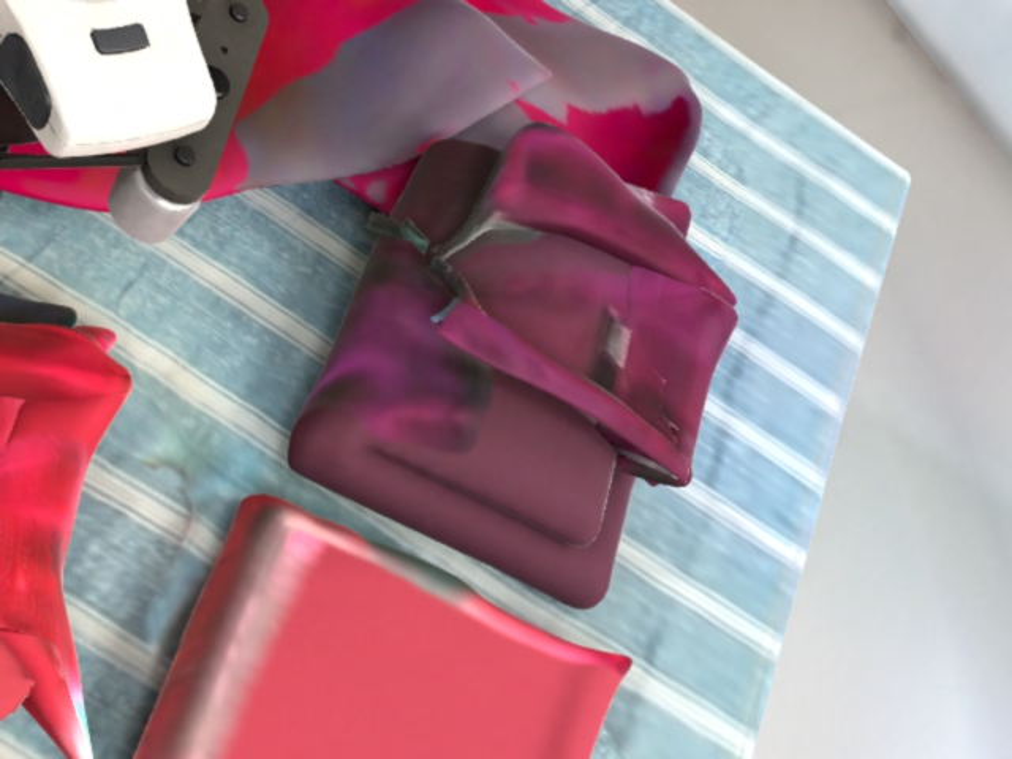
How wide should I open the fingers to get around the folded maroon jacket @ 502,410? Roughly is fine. 21 cm
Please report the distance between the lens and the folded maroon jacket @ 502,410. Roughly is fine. 85 cm
